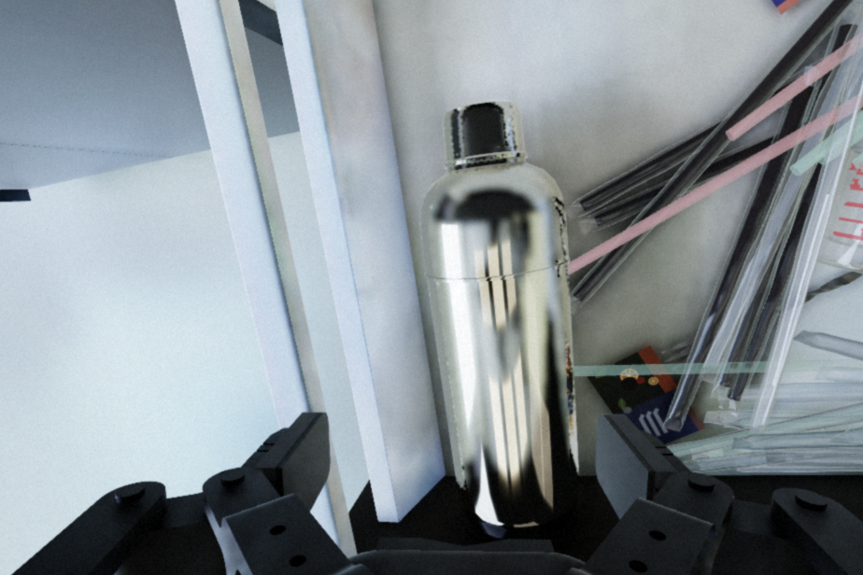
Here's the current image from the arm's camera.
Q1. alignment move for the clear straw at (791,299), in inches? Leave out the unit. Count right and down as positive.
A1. +6.3, -1.3

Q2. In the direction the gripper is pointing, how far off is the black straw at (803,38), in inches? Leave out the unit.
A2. 3.4

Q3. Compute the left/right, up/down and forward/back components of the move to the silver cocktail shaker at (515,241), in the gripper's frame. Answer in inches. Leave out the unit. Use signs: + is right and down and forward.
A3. +0.9, -2.4, +2.4

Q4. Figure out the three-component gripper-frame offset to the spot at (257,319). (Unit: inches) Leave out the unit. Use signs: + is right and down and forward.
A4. -3.3, -1.2, +1.7

